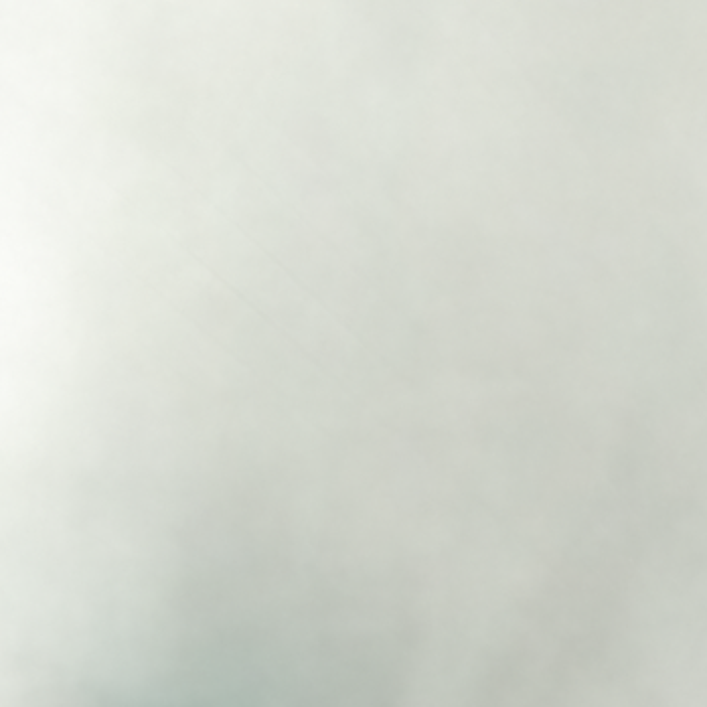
| the surface at (138,620) distance from lens | 9.7 centimeters |
| measured depth of the surface at (592,391) | 10.7 centimeters |
| the surface at (282,491) depth | 9.9 centimeters |
| distance between the surface at (503,527) and the surface at (592,391) | 2.6 centimeters |
